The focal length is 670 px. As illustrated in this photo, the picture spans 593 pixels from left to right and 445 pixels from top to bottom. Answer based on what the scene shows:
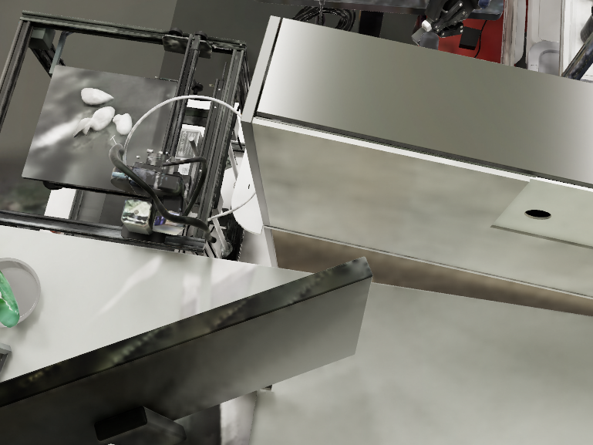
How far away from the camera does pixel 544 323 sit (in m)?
1.062

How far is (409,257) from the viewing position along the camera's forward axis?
105.5 centimetres

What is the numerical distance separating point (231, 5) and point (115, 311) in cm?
206.9

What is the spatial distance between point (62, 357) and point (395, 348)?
52.5cm

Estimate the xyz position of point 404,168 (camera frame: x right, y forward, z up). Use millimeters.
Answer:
(121, 743, 61)

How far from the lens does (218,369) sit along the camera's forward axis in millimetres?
762

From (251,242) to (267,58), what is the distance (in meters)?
0.896

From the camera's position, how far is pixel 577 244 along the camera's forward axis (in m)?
0.843

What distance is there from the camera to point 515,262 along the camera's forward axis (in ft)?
3.155

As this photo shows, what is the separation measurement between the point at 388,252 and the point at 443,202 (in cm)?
25.9

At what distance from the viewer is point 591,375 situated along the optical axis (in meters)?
1.035

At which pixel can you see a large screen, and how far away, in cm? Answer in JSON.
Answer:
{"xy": [23, 423], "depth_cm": 67.8}

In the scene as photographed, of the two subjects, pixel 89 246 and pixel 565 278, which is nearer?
pixel 565 278

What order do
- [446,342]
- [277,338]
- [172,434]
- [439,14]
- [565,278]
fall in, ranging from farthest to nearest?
[439,14] → [446,342] → [565,278] → [172,434] → [277,338]

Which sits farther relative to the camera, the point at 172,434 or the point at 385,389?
the point at 385,389

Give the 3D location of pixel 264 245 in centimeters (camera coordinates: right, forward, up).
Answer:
(-7.7, 160.5, -5.6)

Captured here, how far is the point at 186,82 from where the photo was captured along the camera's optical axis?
3.817 feet

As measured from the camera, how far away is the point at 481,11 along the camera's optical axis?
1567 millimetres
